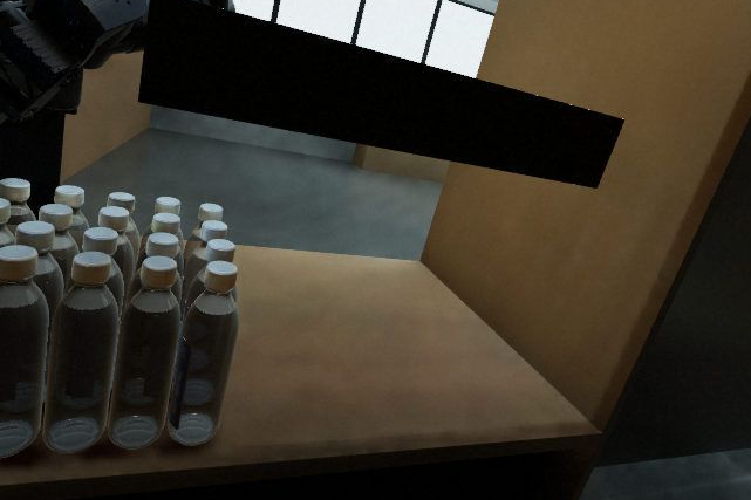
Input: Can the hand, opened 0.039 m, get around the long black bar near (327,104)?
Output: Nope.
